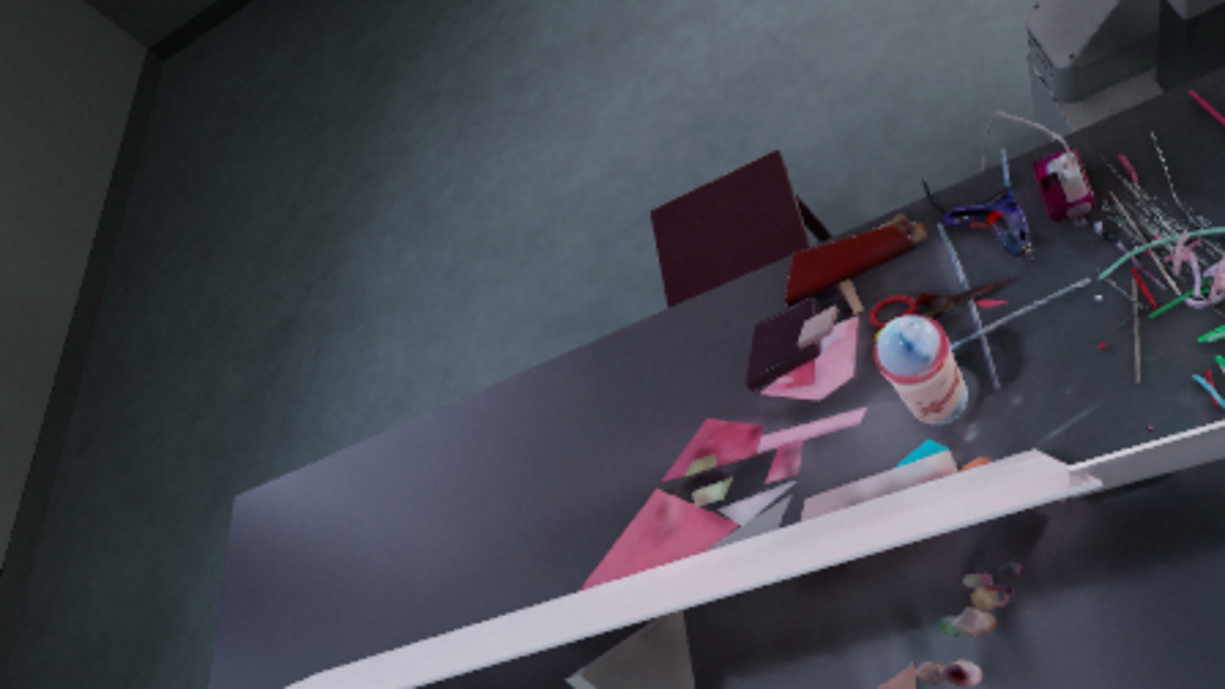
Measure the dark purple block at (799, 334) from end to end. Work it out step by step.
Real size ≈ 15.2 cm
Opposite edges: (749, 359), (836, 316)
Apparent size = √((836 − 749)² + (359 − 316)²) = 97 px
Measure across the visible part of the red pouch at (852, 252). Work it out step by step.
Real size ≈ 19.4 cm
Opposite edges: (787, 281), (901, 232)
Apparent size = √((901 − 787)² + (281 − 232)²) = 124 px
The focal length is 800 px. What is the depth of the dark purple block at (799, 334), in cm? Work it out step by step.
Depth = focal length × real size ÷ apparent size = 800 × 15.2 ÷ 97 = 125.4 cm
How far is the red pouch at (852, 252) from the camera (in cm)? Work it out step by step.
Depth = focal length × real size ÷ apparent size = 800 × 19.4 ÷ 124 = 125.2 cm
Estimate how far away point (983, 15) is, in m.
2.316
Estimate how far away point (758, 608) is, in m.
1.135
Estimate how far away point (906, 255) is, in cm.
126.1
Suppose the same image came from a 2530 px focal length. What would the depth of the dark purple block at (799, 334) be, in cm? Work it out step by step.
Depth = focal length × real size ÷ apparent size = 2530 × 15.2 ÷ 97 = 396.5 cm
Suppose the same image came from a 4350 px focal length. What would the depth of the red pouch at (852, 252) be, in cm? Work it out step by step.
Depth = focal length × real size ÷ apparent size = 4350 × 19.4 ÷ 124 = 680.6 cm
